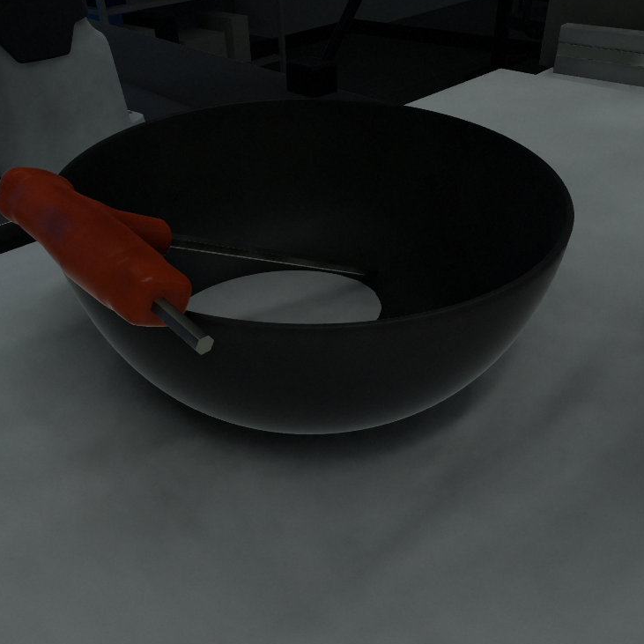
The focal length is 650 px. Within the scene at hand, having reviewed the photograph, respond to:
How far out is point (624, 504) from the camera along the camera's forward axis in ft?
0.61

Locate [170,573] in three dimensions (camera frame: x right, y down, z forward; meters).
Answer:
(-0.037, 0.061, 0.156)

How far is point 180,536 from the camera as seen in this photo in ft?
0.55

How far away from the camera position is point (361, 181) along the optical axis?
29.6 cm

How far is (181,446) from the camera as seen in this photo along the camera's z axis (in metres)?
0.19

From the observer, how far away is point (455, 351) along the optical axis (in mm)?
168

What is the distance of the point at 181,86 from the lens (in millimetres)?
803

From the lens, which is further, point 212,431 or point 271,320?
point 271,320

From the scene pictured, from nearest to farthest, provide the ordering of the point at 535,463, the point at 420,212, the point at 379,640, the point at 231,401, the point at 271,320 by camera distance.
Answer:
1. the point at 379,640
2. the point at 231,401
3. the point at 535,463
4. the point at 271,320
5. the point at 420,212

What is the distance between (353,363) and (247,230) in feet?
0.49

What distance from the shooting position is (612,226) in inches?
13.06

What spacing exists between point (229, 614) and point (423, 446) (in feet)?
0.27

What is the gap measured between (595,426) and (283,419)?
106mm

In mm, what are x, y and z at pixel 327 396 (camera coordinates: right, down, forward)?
(1, 19, 168)

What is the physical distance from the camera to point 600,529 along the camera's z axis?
0.18 m

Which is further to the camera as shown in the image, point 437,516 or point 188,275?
point 188,275

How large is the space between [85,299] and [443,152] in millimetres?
165

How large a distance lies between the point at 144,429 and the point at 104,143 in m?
0.11

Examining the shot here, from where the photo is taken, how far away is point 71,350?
22.4 cm

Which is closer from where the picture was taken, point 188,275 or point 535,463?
point 535,463

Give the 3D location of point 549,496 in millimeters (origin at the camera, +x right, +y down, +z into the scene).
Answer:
(67, 51, 189)

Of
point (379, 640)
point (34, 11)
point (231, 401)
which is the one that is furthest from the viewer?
point (34, 11)

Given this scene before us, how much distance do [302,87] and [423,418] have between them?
24.28 inches
